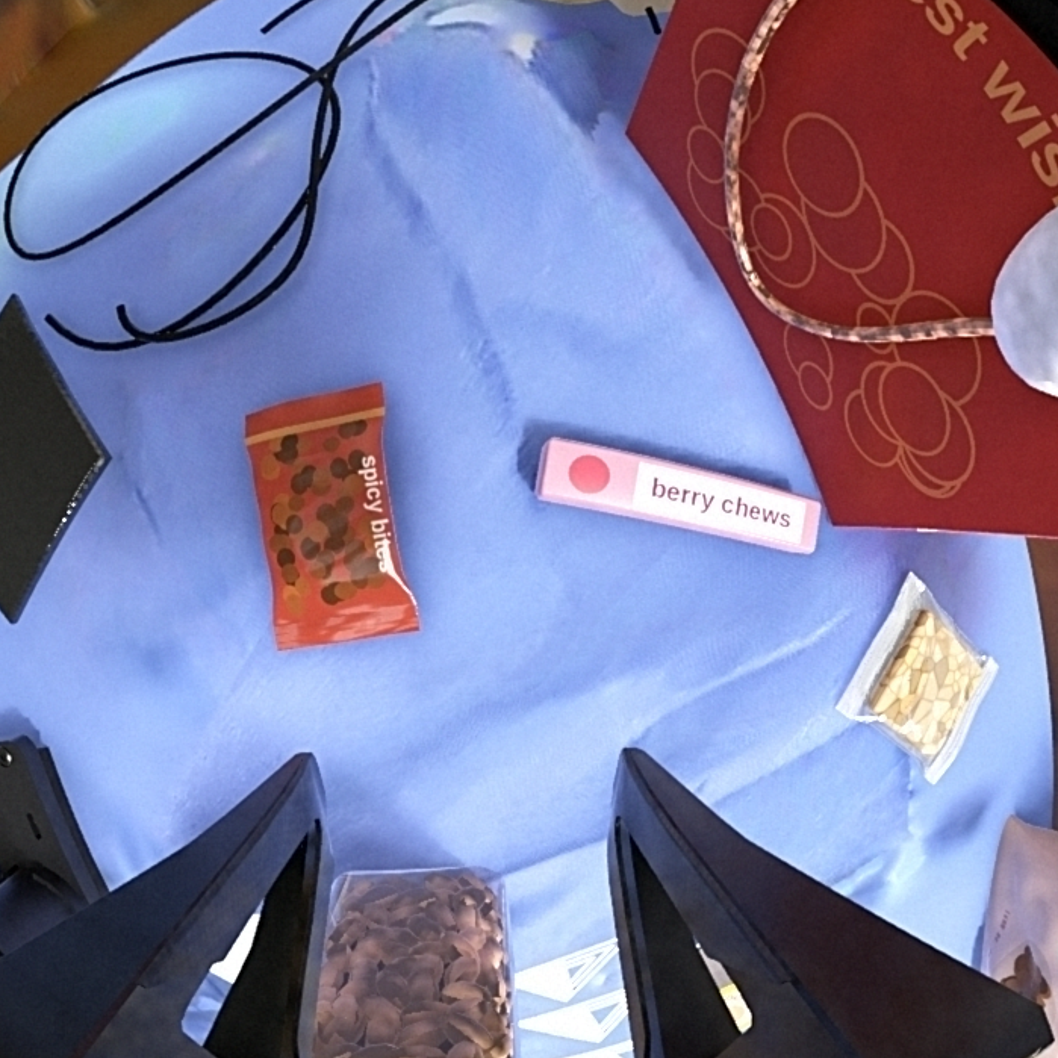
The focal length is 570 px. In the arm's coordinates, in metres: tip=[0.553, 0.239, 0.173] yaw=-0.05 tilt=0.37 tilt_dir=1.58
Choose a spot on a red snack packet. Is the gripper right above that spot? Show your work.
Red snack packet: pixel (315, 479)
Where the gripper would land: (474, 647)
Offset right in the image ≈ -0.054 m
Offset up in the image ≈ 0.063 m
Image right, in the arm's axes = (cos(yaw), sin(yaw)) = (cos(-0.05), sin(-0.05)) = (0.999, -0.050)
Image up, in the arm's axes = (-sin(yaw), cos(yaw)) = (0.050, 0.999)
Move = offset right × image right + offset up × image up = -0.054 × (0.999, -0.050) + 0.063 × (0.050, 0.999) = (-0.051, 0.066) m
Goal = tip + move = (0.553, 0.239) + (-0.051, 0.066) = (0.502, 0.305) m
Distance to move = √((-0.051)² + 0.066²) = 0.083 m
Lined up (within 0.02 m)? 0.083 ≥ 0.02, so no
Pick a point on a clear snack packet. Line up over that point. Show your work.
Clear snack packet: pixel (946, 687)
Where the gripper would land: (474, 647)
Offset right in the image ≈ 0.219 m
Offset up in the image ≈ -0.026 m
Image right, in the arm's axes = (cos(yaw), sin(yaw)) = (cos(-0.05), sin(-0.05)) = (0.999, -0.050)
Image up, in the arm's axes = (-sin(yaw), cos(yaw)) = (0.050, 0.999)
Move = offset right × image right + offset up × image up = 0.219 × (0.999, -0.050) + (-0.026) × (0.050, 0.999) = (0.217, -0.037) m
Goal = tip + move = (0.553, 0.239) + (0.217, -0.037) = (0.770, 0.202) m
Distance to move = √(0.217² + (-0.037)²) = 0.220 m
Lined up already (within 0.02 m)? 0.220 ≥ 0.02, so no
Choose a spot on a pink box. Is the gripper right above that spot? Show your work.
Pink box: pixel (636, 474)
Where the gripper would land: (474, 647)
Offset right in the image ≈ 0.057 m
Offset up in the image ≈ 0.062 m
Image right, in the arm's axes = (cos(yaw), sin(yaw)) = (cos(-0.05), sin(-0.05)) = (0.999, -0.050)
Image up, in the arm's axes = (-sin(yaw), cos(yaw)) = (0.050, 0.999)
Move = offset right × image right + offset up × image up = 0.057 × (0.999, -0.050) + 0.062 × (0.050, 0.999) = (0.060, 0.059) m
Goal = tip + move = (0.553, 0.239) + (0.060, 0.059) = (0.613, 0.298) m
Distance to move = √(0.060² + 0.059²) = 0.084 m
Lined up (within 0.02 m)? 0.084 ≥ 0.02, so no
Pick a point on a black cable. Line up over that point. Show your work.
Black cable: pixel (126, 326)
Where the gripper would land: (474, 647)
Offset right in the image ≈ -0.143 m
Offset up in the image ≈ 0.136 m
Image right, in the arm's axes = (cos(yaw), sin(yaw)) = (cos(-0.05), sin(-0.05)) = (0.999, -0.050)
Image up, in the arm's axes = (-sin(yaw), cos(yaw)) = (0.050, 0.999)
Move = offset right × image right + offset up × image up = -0.143 × (0.999, -0.050) + 0.136 × (0.050, 0.999) = (-0.136, 0.143) m
Goal = tip + move = (0.553, 0.239) + (-0.136, 0.143) = (0.417, 0.382) m
Distance to move = √((-0.136)² + 0.143²) = 0.197 m
Lined up already (within 0.02 m)? 0.197 ≥ 0.02, so no
